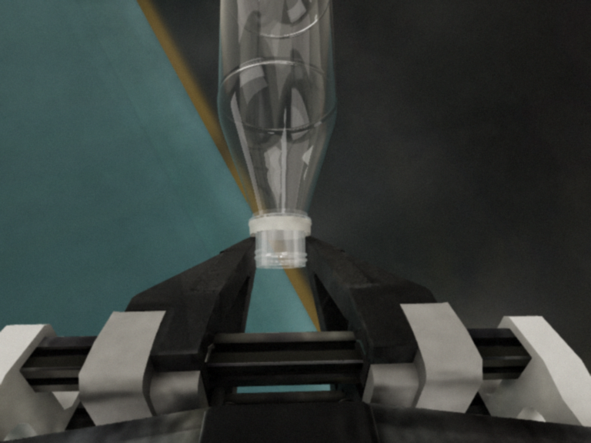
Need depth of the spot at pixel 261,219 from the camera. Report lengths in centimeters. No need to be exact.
14cm.

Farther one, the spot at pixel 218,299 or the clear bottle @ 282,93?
The clear bottle @ 282,93.

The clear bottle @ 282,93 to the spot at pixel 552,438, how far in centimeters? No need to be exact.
14cm.

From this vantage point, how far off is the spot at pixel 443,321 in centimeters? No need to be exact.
8cm.

